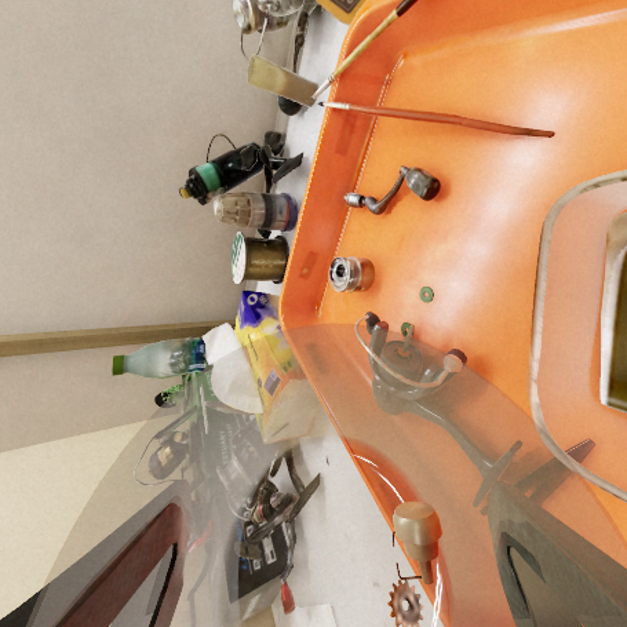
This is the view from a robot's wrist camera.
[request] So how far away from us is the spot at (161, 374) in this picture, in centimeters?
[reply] roughly 49.2 centimeters
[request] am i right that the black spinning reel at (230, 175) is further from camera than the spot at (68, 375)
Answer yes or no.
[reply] no
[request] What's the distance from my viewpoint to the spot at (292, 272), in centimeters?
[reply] roughly 30.0 centimeters
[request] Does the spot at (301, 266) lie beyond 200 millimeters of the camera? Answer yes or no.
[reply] yes
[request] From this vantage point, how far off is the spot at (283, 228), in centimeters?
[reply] roughly 37.1 centimeters
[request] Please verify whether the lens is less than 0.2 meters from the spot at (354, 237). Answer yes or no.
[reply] no
